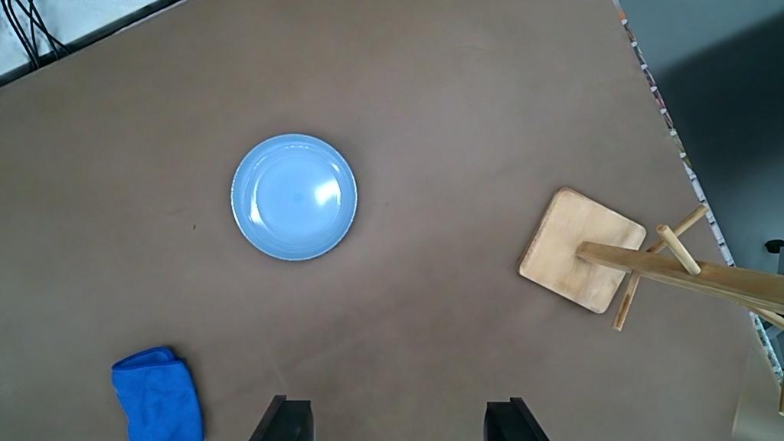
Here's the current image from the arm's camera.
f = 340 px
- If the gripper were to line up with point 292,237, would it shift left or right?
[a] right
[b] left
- [b] left
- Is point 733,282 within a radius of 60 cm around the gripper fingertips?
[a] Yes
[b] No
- [a] Yes
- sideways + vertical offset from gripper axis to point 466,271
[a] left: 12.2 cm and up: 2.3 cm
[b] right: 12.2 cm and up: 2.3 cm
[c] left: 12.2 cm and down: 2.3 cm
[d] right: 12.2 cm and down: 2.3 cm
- [d] right: 12.2 cm and down: 2.3 cm
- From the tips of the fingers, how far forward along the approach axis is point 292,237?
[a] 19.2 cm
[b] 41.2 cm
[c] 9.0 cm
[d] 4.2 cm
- [b] 41.2 cm
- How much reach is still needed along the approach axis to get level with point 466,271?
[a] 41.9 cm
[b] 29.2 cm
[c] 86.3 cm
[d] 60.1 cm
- [a] 41.9 cm
